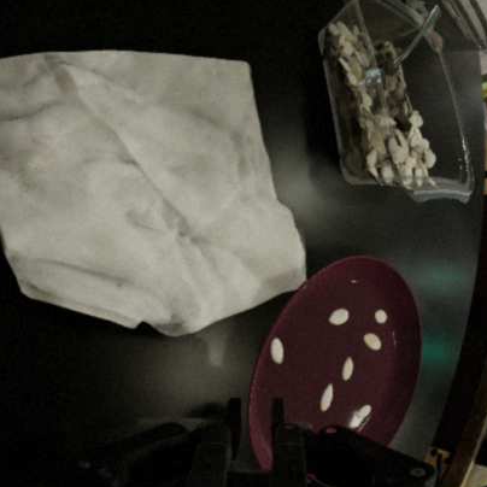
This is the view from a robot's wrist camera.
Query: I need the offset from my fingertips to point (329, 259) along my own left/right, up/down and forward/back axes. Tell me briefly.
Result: Shift 51 mm right, 93 mm up and 54 mm forward.
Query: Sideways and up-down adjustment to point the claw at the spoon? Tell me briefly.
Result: 177 mm right and 330 mm up, then it's aligned.
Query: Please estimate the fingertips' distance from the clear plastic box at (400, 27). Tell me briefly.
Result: It's 337 mm.
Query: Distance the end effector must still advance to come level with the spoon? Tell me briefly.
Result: Roughly 40 mm ahead of the tips.
